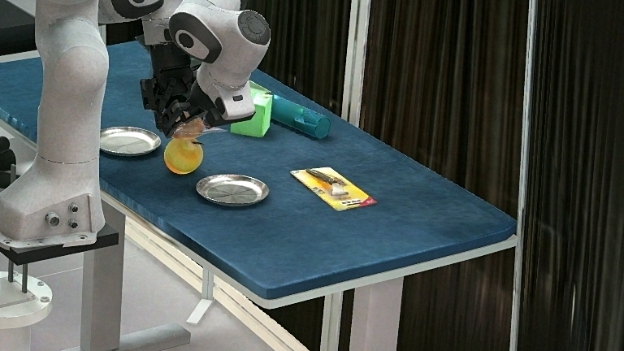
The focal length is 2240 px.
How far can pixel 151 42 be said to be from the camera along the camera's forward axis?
166.85 inches

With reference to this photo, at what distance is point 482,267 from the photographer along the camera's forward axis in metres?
4.675

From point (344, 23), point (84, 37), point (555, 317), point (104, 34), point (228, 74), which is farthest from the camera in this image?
point (104, 34)

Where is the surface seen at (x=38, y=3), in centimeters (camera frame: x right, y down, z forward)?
(-47.1, -29.6, 386.1)

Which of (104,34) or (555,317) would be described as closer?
(555,317)

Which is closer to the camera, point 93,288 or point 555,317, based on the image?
point 555,317

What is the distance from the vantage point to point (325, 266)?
3977 mm

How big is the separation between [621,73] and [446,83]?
0.665m

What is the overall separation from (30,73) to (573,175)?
1.240 m

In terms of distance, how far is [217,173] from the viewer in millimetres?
4327

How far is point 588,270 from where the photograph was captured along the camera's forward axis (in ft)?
13.735

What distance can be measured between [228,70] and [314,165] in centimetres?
41.4

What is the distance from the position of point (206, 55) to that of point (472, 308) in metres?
0.996

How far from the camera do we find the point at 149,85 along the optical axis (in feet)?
13.889

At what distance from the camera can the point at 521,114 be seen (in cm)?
448.8

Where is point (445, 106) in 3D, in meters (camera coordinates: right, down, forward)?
(0.275, -0.141, 4.607)

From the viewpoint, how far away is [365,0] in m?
4.642
